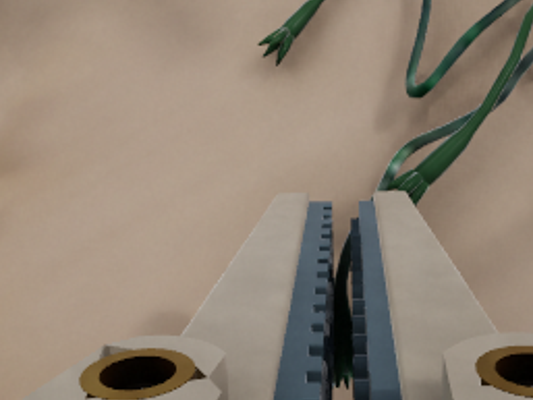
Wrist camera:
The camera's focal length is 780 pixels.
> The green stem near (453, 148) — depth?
10.9 cm
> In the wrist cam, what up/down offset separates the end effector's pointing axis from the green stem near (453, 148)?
Up: 1.4 cm
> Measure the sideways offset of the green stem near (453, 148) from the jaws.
Right: 1.5 cm
